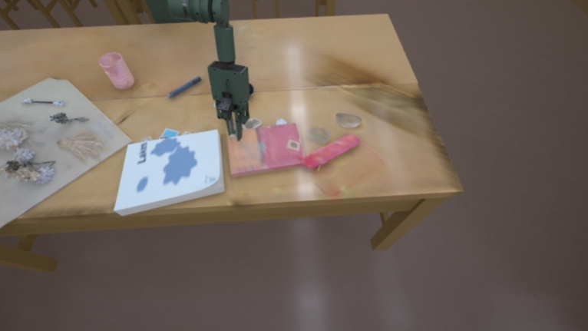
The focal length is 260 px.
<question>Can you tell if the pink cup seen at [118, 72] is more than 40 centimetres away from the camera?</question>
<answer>yep</answer>
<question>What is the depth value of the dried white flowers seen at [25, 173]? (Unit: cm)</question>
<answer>74.3 centimetres</answer>
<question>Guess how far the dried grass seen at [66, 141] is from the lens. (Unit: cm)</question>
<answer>86.8 centimetres</answer>
